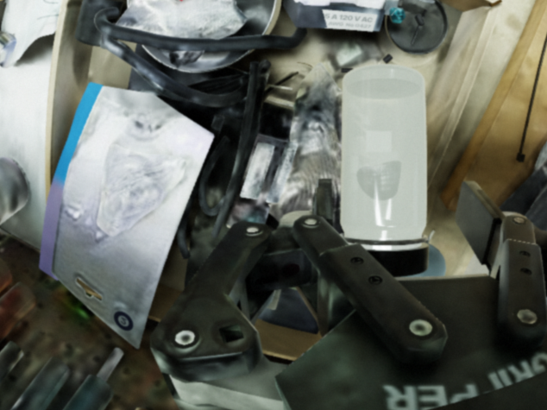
How wide does the hand have to open to take the translucent container located at [374, 197] in cm?
4.4 cm
need distance the flat white packet located at [104, 237] to the translucent container located at [374, 197]
Measure in cm.
16.7 cm
length the translucent container located at [374, 197] please
Measure in cm.
9.0 cm
